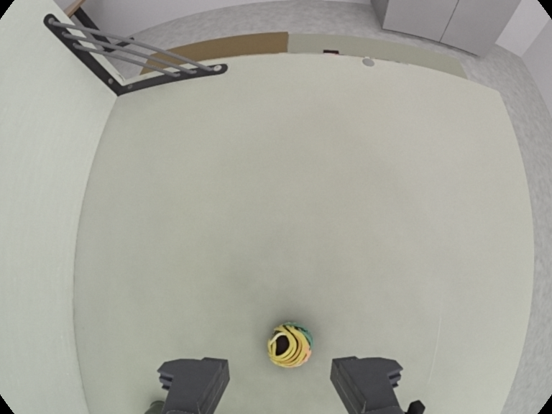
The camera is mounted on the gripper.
What's the depth of the spot at [220, 402] in this frame?
[1] 0.159m [2] 0.055m [3] 0.094m
Answer:
[1] 0.159m
What depth would a depth sensor at the camera report for the spot at [415, 378]?
[1] 0.142m [2] 0.030m [3] 0.066m
Answer:
[1] 0.142m
Depth of the spot at [436, 214] from the viewer?
[1] 0.174m [2] 0.054m [3] 0.030m [4] 0.097m
Answer:
[1] 0.174m
Using depth, how far is the spot at [220, 402] from the spot at [192, 111]?
[1] 0.305m [2] 0.065m [3] 0.141m [4] 0.030m
Answer:
[1] 0.305m
is the spot at [371, 48] closer than 0.2m to the camera
[1] Yes [2] No
Answer:
[2] No
Does the camera see the spot at [192, 111] from a shorter distance than the spot at [369, 226]?
[1] No [2] Yes
Answer:
[1] No
